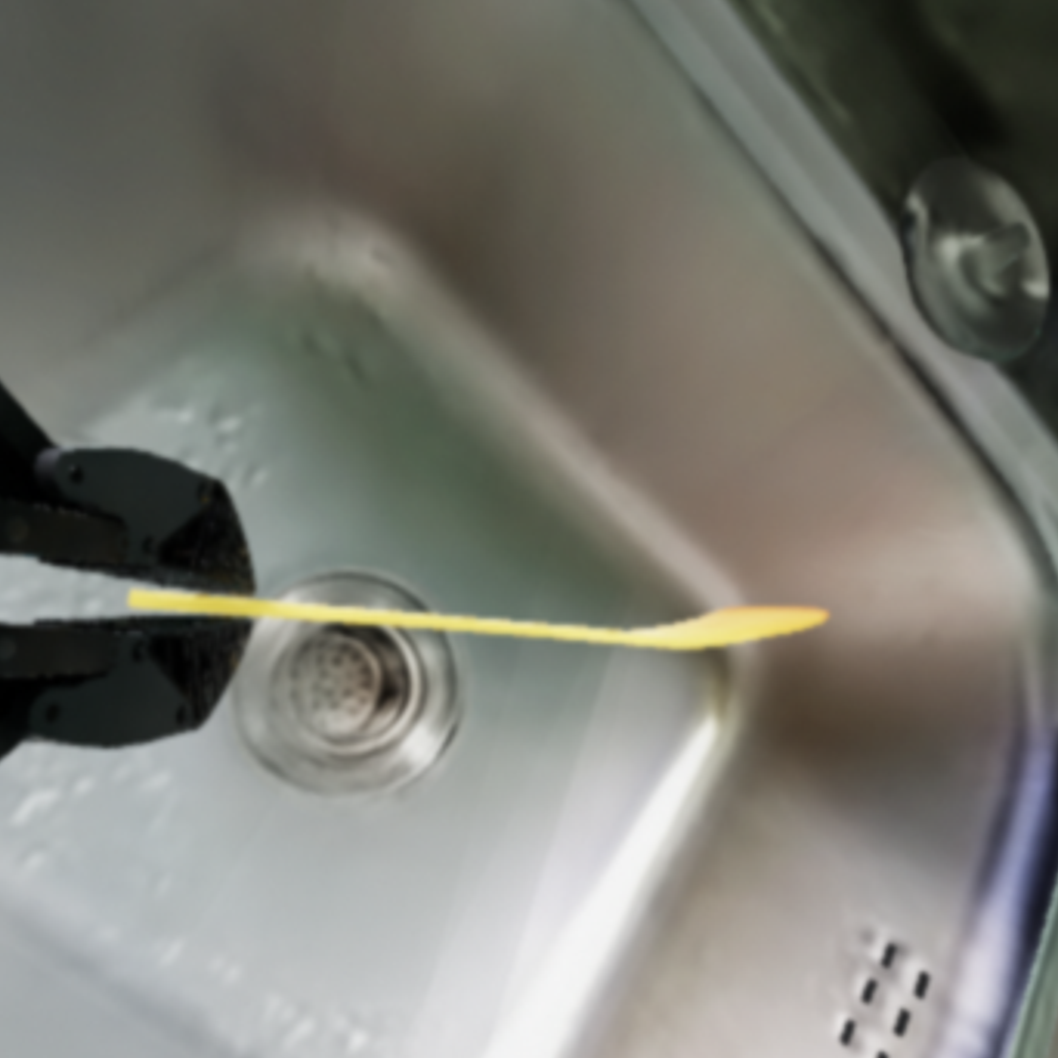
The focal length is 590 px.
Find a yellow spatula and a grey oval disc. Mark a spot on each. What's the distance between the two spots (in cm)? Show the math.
Yellow spatula: at (762, 626), depth: about 26.9 cm
Grey oval disc: at (982, 233), depth: about 22.1 cm
Offset in the image plane: about 16.0 cm
Depth offset = 26.9 - 22.1 = 4.8 cm
Straight-line distance = sqrt(offset in the image plane^2 + depth offset^2) = sqrt(16.0^2 + 4.8^2) = 16.7 cm
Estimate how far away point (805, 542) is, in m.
0.288
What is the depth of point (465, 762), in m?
0.300
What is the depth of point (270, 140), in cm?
23.0
